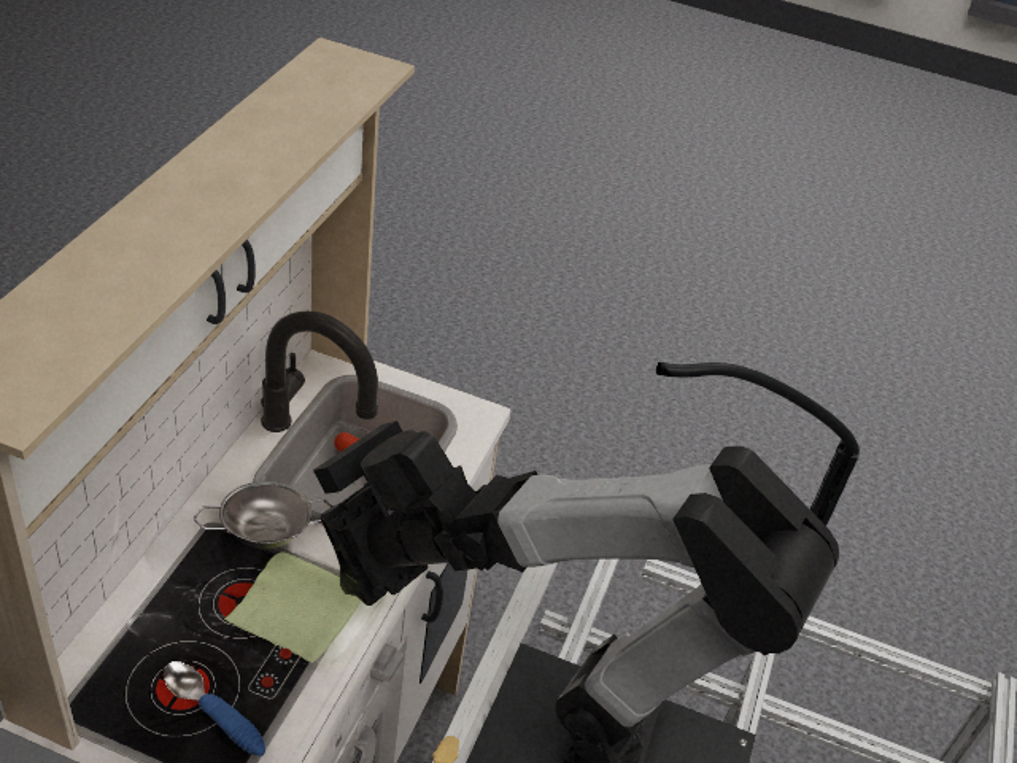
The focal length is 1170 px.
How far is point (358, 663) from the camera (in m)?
1.156
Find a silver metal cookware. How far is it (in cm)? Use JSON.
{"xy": [255, 512], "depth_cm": 131.7}
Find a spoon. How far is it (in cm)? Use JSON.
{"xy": [189, 682], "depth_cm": 114.7}
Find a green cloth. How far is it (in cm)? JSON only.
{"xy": [305, 596], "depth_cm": 123.4}
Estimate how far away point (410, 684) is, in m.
1.506
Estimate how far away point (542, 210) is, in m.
2.995
